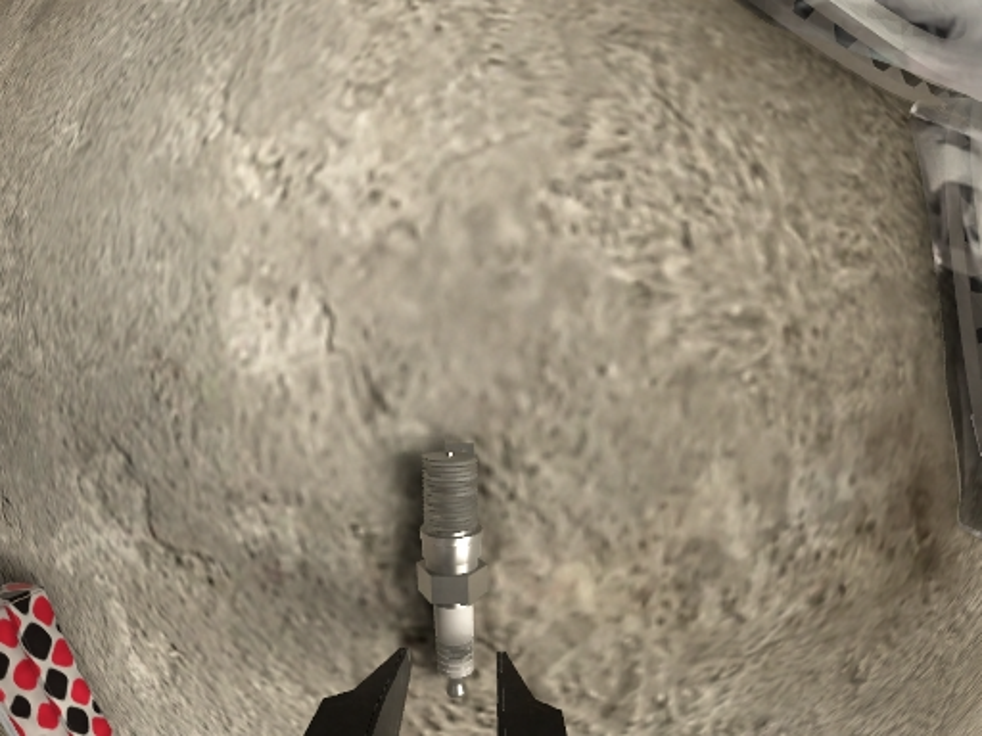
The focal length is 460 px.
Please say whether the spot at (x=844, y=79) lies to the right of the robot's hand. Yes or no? Yes.
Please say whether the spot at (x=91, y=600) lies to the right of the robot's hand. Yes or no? No.
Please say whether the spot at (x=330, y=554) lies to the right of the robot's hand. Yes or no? No.
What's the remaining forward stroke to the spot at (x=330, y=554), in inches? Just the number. 0.6
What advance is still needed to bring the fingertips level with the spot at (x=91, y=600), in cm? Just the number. 1.4
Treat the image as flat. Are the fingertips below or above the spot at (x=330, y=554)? Below.
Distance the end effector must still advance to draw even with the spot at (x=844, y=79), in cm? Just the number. 1.5
